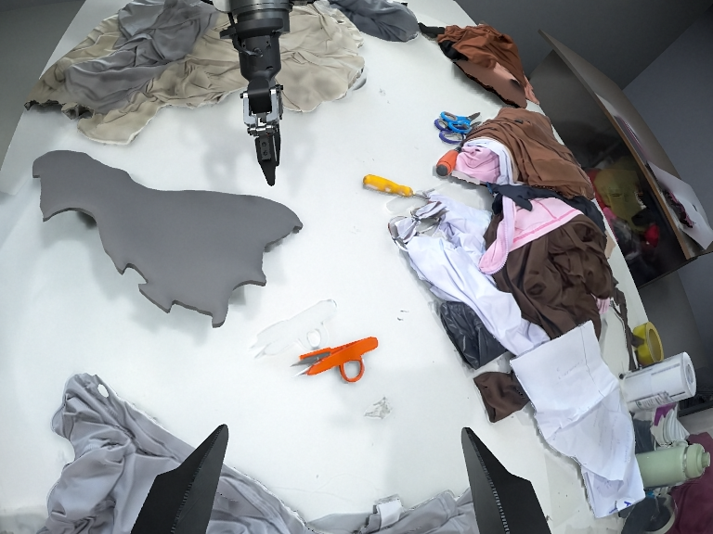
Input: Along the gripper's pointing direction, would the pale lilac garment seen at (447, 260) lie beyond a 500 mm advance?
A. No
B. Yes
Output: A. No
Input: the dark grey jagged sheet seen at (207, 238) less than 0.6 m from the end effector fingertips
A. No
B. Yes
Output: B. Yes
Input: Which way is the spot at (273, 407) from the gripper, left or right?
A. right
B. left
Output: B. left
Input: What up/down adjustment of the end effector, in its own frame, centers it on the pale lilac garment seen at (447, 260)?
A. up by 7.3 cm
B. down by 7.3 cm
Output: B. down by 7.3 cm
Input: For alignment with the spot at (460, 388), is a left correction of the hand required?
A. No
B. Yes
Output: A. No
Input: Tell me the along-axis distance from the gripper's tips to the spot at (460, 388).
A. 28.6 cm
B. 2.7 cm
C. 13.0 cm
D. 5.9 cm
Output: A. 28.6 cm
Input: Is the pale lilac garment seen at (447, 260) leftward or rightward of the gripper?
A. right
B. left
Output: A. right
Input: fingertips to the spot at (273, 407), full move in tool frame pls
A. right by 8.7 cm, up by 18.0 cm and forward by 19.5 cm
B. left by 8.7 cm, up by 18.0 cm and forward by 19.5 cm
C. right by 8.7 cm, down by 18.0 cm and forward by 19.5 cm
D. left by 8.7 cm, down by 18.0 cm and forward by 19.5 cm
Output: D. left by 8.7 cm, down by 18.0 cm and forward by 19.5 cm
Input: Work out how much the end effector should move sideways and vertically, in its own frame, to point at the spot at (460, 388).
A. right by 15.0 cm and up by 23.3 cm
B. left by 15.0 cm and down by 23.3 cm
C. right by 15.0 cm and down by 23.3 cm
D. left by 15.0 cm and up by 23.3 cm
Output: C. right by 15.0 cm and down by 23.3 cm
